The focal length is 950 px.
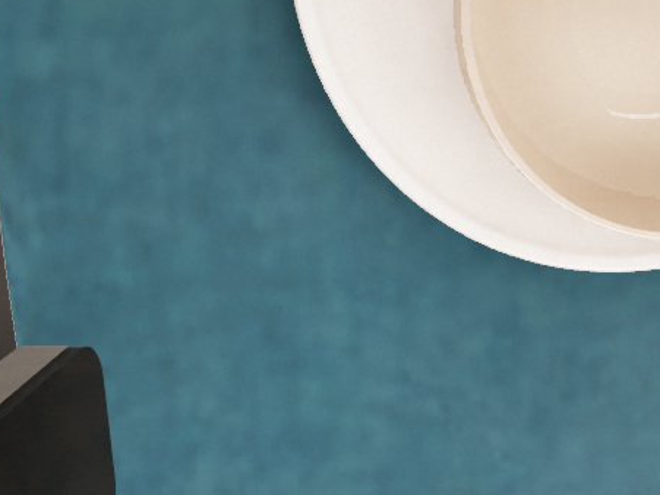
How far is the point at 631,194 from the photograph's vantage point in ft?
0.888

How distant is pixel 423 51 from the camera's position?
0.313 meters

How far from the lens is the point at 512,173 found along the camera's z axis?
314 millimetres

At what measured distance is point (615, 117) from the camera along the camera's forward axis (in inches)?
11.49

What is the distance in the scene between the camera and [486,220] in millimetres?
305

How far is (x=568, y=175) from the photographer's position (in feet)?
0.882

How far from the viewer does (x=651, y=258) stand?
0.986ft

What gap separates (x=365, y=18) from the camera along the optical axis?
0.302 m
